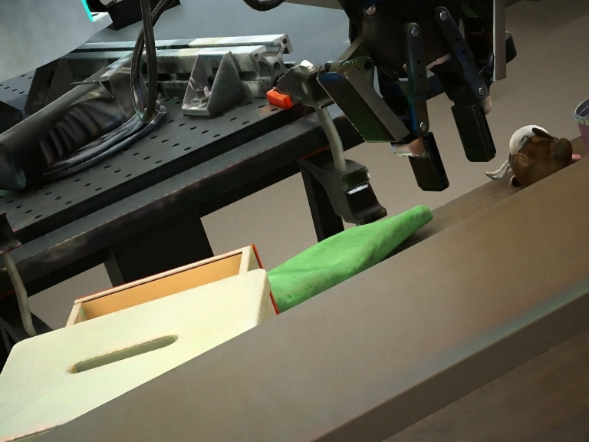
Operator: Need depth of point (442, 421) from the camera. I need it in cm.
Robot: about 113 cm
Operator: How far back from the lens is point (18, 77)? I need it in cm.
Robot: about 205 cm
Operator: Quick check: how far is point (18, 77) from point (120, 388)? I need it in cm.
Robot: about 108 cm
